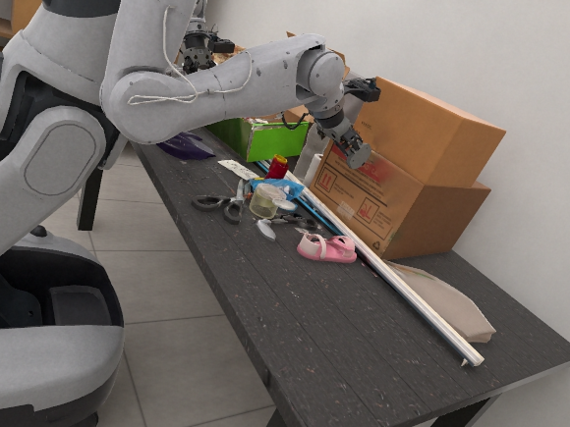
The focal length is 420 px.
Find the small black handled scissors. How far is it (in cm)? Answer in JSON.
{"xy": [293, 217], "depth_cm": 98.4}
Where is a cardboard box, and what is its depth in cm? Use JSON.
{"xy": [431, 157], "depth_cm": 86.4}
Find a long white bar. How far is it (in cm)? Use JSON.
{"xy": [414, 299], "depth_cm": 81.9}
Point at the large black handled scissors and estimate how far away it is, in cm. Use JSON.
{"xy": [220, 200], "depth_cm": 91.9}
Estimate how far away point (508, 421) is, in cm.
110.8
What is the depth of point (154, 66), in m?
0.578
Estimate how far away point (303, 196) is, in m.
1.113
